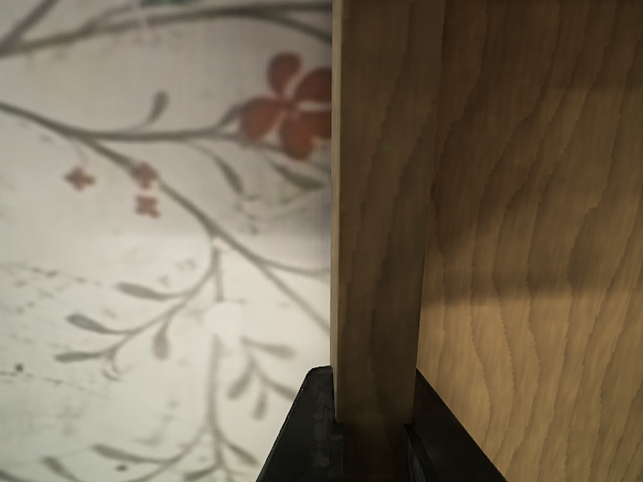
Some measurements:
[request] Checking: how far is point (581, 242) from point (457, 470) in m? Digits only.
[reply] 0.051
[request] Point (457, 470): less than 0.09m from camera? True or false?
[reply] True
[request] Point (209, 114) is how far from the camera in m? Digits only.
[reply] 0.096
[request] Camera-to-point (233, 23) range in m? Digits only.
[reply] 0.090
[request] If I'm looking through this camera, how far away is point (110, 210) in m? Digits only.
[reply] 0.102
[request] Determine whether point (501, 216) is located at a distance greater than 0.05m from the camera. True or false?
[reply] True
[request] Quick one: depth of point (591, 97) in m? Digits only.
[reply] 0.089
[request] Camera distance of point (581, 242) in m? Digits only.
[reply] 0.099
